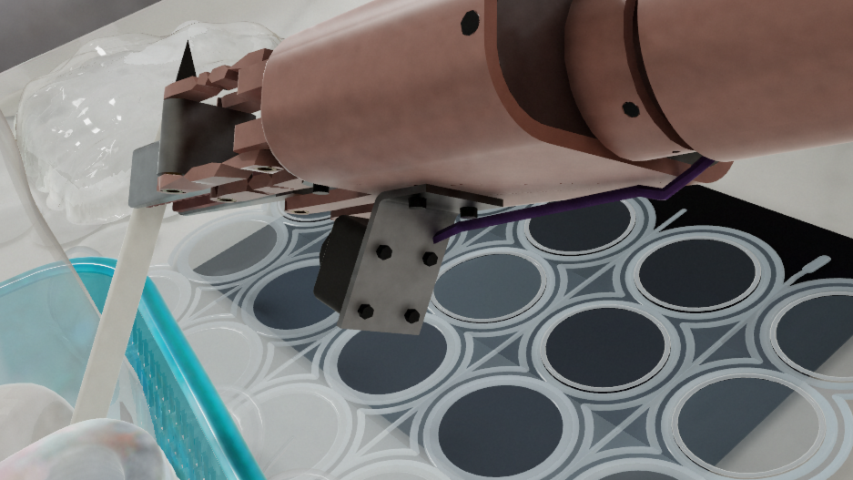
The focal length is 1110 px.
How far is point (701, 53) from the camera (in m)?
0.205
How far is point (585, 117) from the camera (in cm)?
23.2
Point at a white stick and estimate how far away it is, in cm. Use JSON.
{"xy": [127, 287], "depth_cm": 39.7}
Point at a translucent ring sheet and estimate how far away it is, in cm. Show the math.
Pixel: (768, 427)
Edges: (671, 425), (825, 425)
Apparent size = 825 - 671 = 154 px
Actual size ≈ 5.6 cm
Distance from the camera = focal length * actual size / apparent size = 1110 * 5.6 / 154 = 40.4 cm
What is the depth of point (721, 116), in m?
0.209
